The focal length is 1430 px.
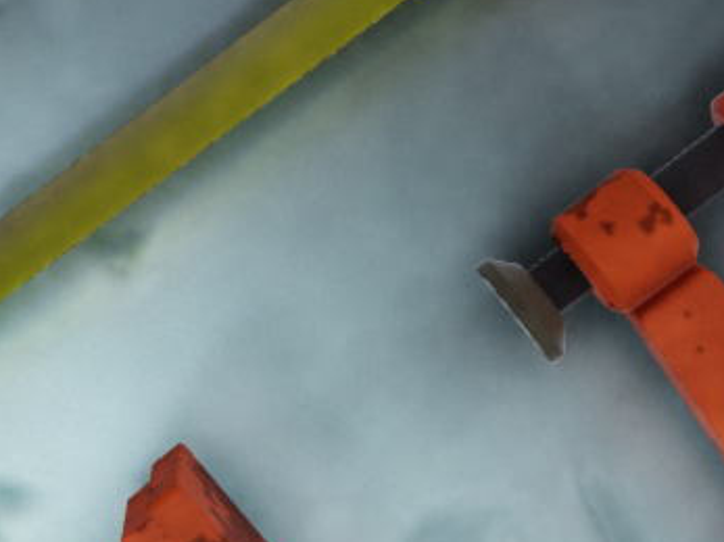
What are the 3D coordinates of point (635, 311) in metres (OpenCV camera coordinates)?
(0.037, 0.006, 0.200)

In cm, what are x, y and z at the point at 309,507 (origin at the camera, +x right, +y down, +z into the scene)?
(-0.8, 3.6, 21.6)

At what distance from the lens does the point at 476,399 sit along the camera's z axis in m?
0.21

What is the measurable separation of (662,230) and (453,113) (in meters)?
0.04

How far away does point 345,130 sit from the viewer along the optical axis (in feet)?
0.68

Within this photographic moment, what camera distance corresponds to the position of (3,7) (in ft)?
0.66

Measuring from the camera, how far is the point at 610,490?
21.9 centimetres

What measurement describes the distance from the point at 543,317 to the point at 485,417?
2.7cm

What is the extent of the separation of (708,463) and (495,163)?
55 millimetres

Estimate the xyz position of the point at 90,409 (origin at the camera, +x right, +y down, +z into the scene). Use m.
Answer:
(-0.041, 0.021, 0.212)

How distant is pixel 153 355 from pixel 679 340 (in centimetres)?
7.4

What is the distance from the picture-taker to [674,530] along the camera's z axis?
220 mm

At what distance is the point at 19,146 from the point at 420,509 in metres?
0.08

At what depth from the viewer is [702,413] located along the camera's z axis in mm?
202

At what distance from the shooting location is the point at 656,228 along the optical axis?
19.3 centimetres

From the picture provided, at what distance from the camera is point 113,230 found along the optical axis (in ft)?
0.68

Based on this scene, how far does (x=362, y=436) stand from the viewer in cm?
21.5
